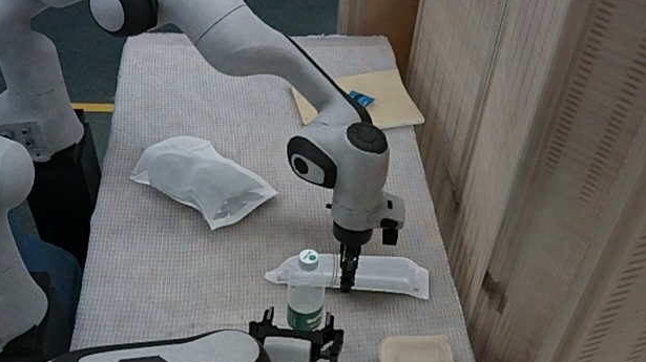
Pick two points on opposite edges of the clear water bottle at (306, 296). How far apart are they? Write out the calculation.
Actual span ≈ 6.0 cm
Opposite edges: (287, 295), (324, 297)
Span in the image = sqrt((324 - 287)^2 + (297 - 295)^2) = 37 px
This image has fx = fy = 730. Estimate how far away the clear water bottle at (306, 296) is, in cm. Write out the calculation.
Depth = focal length * actual span / span in the image = 730 * 6.0 / 37 = 118.4 cm
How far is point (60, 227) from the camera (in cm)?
173.0
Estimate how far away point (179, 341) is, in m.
0.877
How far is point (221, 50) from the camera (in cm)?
117.0
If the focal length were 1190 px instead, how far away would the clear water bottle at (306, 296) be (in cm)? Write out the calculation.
Depth = focal length * actual span / span in the image = 1190 * 6.0 / 37 = 193.0 cm
